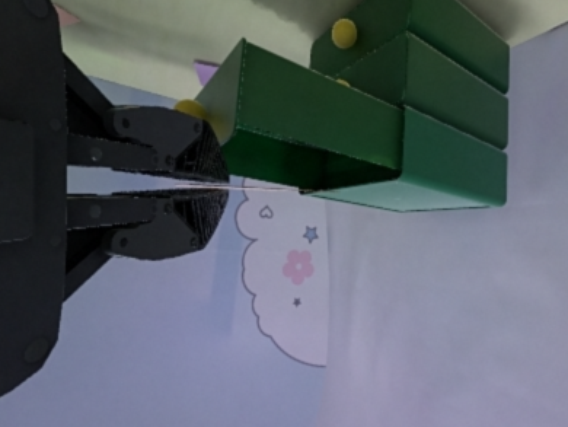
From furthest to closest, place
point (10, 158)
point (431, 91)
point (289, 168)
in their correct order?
point (289, 168), point (431, 91), point (10, 158)

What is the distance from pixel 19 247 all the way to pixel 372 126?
257mm

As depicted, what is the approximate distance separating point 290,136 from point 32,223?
0.186 m

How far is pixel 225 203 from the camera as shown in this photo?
192 millimetres

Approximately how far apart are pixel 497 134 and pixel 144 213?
0.406 m

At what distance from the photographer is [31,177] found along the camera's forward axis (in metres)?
0.068

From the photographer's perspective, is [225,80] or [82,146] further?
[225,80]

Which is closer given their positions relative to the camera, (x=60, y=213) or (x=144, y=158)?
(x=60, y=213)

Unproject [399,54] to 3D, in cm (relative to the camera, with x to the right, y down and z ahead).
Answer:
(11.7, -15.4, 30.4)

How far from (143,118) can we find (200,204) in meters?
0.049

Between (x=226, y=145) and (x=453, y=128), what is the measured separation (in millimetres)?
258

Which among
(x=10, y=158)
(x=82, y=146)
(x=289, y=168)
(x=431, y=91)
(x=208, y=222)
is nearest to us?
(x=10, y=158)

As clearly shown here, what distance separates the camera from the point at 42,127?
7.2 cm

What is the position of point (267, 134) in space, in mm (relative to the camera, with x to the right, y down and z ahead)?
(-14, -99, 422)

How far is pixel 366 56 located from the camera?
0.352m

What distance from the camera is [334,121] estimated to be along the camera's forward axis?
25.8 centimetres

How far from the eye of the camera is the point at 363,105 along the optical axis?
0.274 m

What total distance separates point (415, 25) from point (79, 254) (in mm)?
334

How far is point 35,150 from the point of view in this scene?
0.234 feet

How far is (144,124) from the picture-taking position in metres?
0.120

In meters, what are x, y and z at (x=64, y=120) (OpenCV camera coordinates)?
(-0.044, -0.019, 0.076)

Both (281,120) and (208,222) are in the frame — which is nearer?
(208,222)

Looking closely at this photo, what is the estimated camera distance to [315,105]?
25.0 cm
